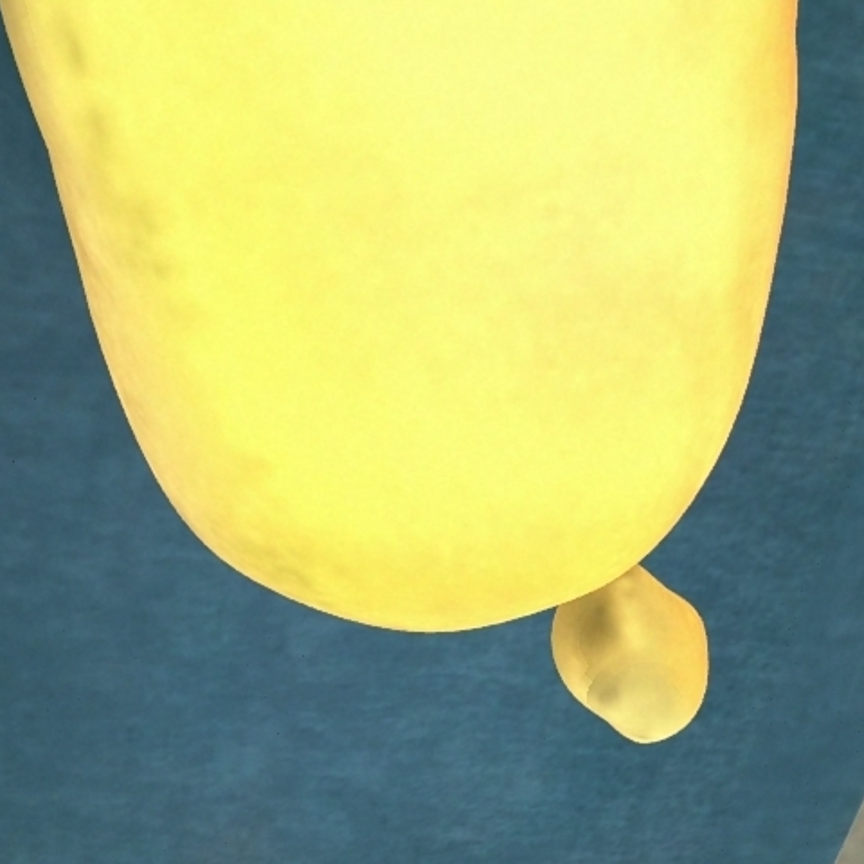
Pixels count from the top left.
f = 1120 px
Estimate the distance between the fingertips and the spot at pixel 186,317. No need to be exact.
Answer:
Distance from the claw tips to the spot at pixel 186,317 is estimated at 0.06 metres.
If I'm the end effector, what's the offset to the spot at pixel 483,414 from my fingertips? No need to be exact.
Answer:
For the tool tip to get to the spot at pixel 483,414, move it 0.01 metres to the right, 0.01 metres up and 0.05 metres forward.
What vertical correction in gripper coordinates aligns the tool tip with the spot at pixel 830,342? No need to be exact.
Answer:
The up/down move of the end effector in its own frame that lines it up with the spot at pixel 830,342 is 0.04 metres down.
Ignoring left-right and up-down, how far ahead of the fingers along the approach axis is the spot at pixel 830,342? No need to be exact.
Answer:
The remaining forward travel before the fingers are even with the spot at pixel 830,342 is 0.19 metres.
